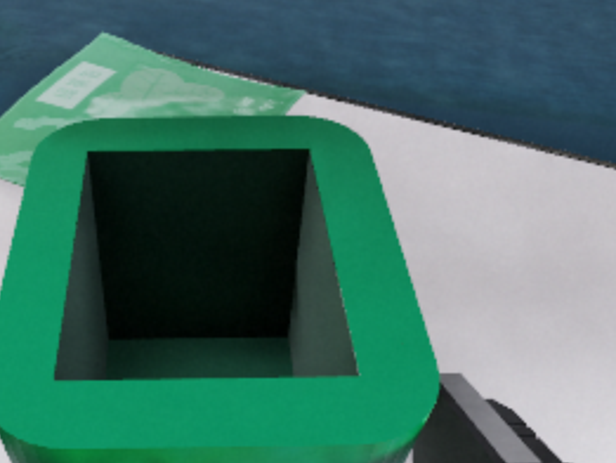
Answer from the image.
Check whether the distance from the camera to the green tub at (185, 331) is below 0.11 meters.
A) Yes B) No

B

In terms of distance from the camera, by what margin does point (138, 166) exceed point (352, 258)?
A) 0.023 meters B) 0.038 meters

A

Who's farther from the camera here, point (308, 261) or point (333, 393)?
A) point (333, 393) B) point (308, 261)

B

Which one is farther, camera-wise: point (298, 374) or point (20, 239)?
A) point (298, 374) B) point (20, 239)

A

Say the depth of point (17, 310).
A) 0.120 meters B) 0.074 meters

A

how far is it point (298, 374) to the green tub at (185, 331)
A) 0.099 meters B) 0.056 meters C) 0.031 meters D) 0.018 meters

C

